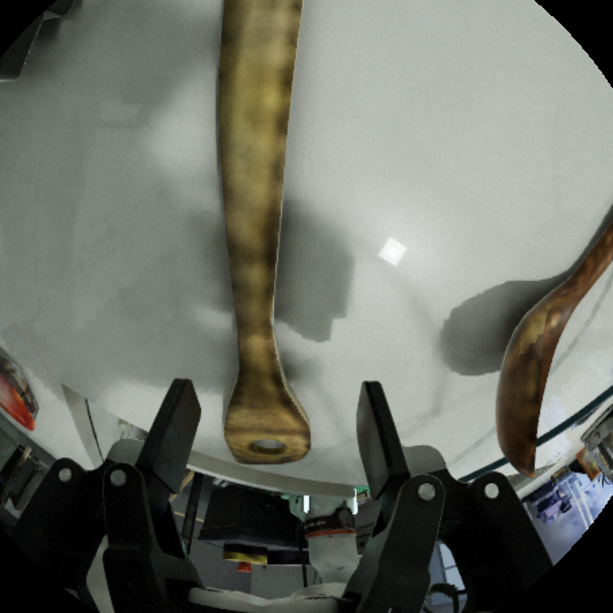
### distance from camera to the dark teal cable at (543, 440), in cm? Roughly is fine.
14 centimetres

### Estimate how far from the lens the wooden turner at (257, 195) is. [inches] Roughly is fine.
3 inches

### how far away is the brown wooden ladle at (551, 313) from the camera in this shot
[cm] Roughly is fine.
11 centimetres

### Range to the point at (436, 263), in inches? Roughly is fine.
4 inches

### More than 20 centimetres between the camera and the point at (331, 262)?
nope

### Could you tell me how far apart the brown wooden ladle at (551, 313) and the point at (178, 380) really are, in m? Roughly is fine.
0.20 metres

